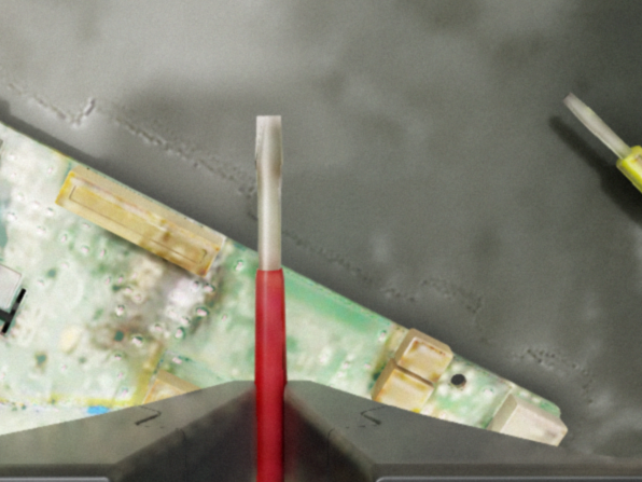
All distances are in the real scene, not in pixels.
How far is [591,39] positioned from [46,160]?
0.116 metres

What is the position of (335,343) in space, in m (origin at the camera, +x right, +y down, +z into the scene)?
(0.003, 0.023, 0.191)

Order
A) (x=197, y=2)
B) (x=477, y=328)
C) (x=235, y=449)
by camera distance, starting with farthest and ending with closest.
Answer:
(x=477, y=328) → (x=197, y=2) → (x=235, y=449)

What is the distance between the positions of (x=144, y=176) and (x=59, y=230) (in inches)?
0.85

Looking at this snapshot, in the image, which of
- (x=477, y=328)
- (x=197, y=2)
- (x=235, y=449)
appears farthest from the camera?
(x=477, y=328)

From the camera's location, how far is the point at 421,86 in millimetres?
179

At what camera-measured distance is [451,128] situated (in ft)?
0.597

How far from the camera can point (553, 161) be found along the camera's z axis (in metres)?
0.184

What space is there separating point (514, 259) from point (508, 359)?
24 mm

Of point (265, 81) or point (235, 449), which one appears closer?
point (235, 449)

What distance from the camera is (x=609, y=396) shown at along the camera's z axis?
0.658ft

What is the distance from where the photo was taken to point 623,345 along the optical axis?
0.197 m

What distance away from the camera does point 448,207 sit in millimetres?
187

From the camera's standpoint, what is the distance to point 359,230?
18.8 centimetres

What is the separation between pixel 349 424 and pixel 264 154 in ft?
0.154

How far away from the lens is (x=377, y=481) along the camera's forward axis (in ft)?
0.205

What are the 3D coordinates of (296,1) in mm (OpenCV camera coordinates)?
(-5, -49, 174)

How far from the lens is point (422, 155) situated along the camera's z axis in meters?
0.183

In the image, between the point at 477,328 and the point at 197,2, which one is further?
the point at 477,328

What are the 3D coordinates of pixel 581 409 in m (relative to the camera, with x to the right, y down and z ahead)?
(0.061, 0.039, 0.201)

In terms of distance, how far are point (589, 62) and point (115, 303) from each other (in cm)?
11.3

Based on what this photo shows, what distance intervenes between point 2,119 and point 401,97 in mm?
85
